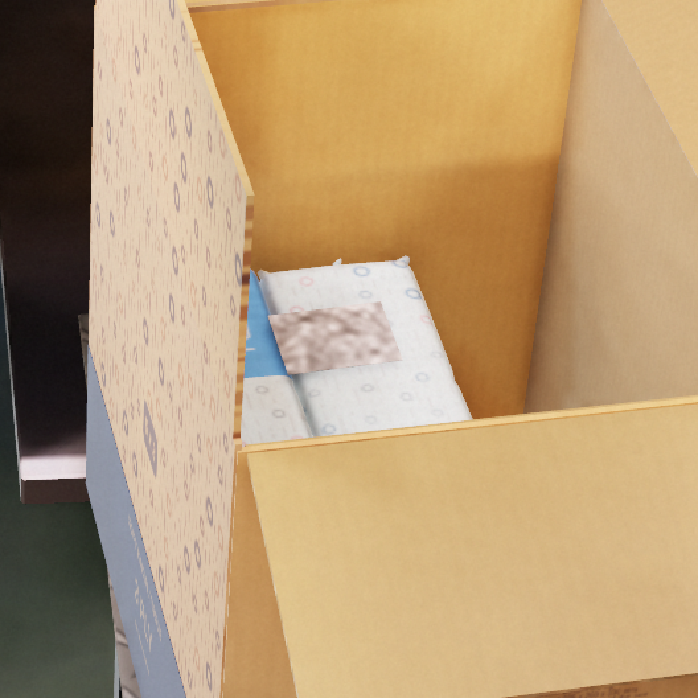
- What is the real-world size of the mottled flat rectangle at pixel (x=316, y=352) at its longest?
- End to end, the mottled flat rectangle at pixel (x=316, y=352) spans about 0.06 m.
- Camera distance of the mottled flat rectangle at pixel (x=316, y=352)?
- The photo places the mottled flat rectangle at pixel (x=316, y=352) at a depth of 1.57 m.
